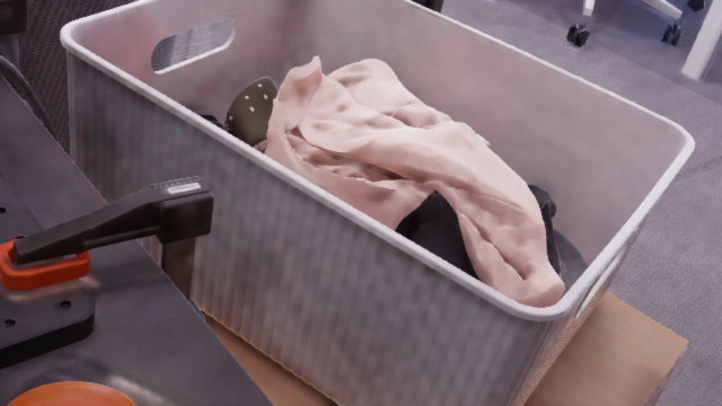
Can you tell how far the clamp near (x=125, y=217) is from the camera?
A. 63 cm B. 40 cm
B.

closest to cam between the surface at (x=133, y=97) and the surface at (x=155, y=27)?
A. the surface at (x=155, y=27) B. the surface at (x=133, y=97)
B.

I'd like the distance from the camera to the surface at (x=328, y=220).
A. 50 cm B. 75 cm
A.

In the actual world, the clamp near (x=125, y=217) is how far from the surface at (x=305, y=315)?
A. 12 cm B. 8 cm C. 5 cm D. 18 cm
D.

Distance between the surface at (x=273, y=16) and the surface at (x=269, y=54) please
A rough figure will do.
4 cm

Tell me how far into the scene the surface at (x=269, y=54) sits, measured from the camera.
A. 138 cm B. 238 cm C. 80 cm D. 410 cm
C.

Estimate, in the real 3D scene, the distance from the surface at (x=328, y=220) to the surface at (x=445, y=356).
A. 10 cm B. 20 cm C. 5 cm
A.

